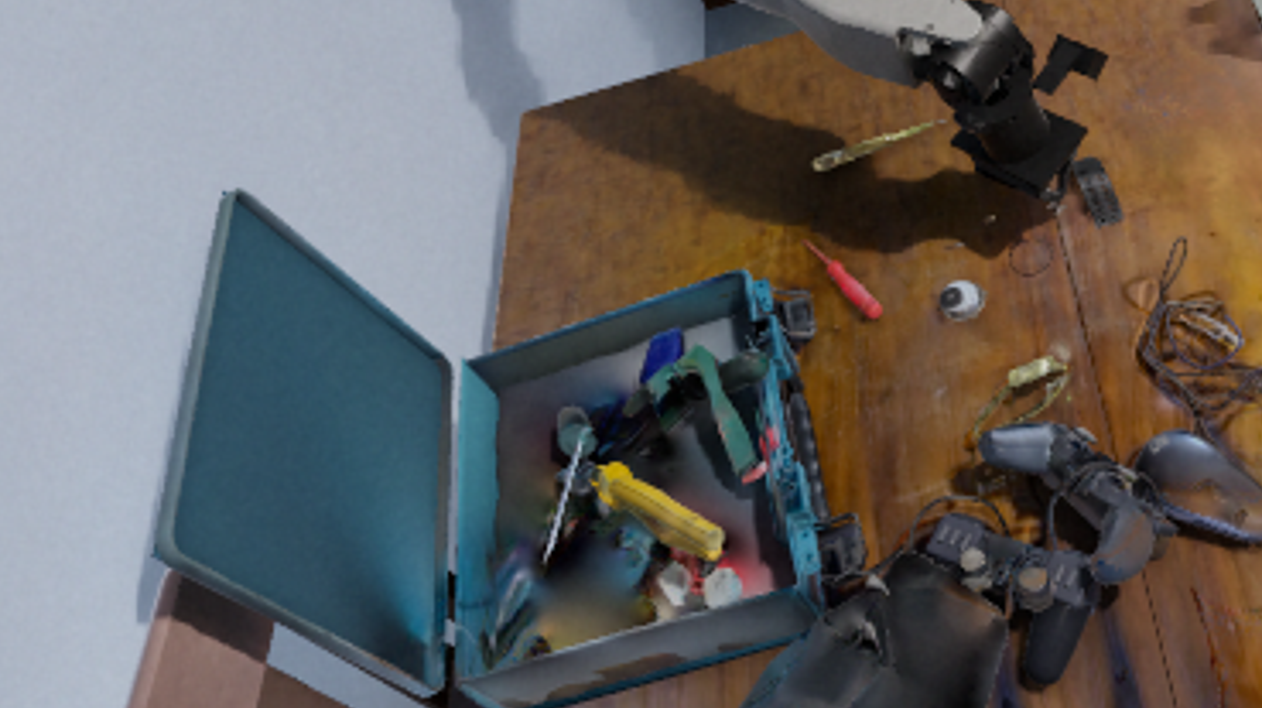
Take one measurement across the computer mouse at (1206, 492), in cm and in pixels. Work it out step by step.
Real size ≈ 5.8 cm
Endpoints: (1183, 521), (1233, 462)
Size in the image = sqrt((1233 - 1183)^2 + (521 - 462)^2) = 77 px
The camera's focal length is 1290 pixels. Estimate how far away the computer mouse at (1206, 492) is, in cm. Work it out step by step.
Distance from the camera = focal length * real size / size in the image = 1290 * 5.8 / 77 = 97.2 cm
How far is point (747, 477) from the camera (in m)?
1.040
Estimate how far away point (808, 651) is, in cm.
94.3
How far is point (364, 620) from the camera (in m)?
0.960
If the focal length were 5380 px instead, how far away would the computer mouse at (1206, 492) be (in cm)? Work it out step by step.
Distance from the camera = focal length * real size / size in the image = 5380 * 5.8 / 77 = 405.2 cm
